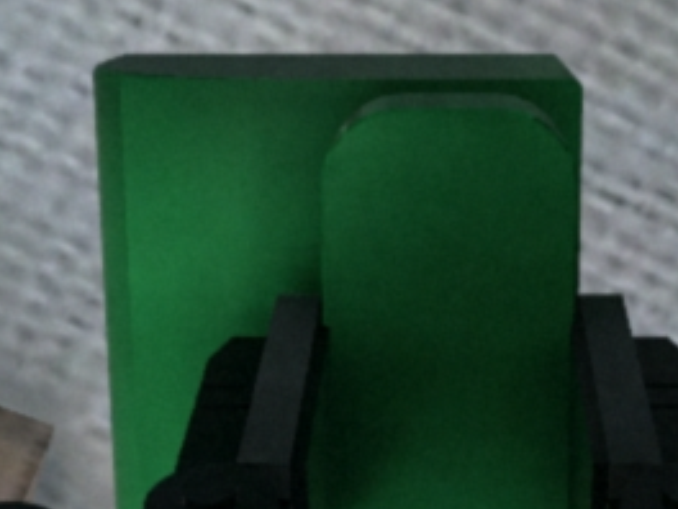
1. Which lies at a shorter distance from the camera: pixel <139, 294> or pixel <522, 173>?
pixel <522, 173>
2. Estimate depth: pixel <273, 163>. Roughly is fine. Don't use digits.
eighteen centimetres
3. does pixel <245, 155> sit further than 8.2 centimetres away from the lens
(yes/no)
yes
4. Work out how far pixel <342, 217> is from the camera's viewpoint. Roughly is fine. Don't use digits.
seventeen centimetres
